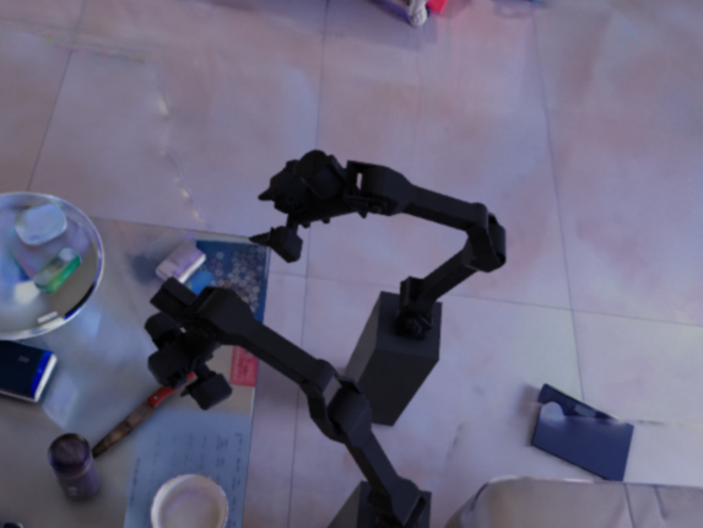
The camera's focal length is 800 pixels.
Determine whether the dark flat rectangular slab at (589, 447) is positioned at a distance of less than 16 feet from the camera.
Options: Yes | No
Yes
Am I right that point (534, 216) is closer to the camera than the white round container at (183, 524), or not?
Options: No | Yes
No
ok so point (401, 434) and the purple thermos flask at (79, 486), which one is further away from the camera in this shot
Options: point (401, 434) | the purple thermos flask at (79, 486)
point (401, 434)
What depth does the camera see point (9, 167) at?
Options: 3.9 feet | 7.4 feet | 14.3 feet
7.4 feet
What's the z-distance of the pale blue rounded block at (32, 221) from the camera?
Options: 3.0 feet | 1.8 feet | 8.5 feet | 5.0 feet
5.0 feet
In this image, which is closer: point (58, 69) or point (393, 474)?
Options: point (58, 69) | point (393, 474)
point (393, 474)
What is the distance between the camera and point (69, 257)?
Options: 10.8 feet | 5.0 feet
5.0 feet
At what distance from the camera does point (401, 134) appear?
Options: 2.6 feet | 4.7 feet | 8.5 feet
8.5 feet
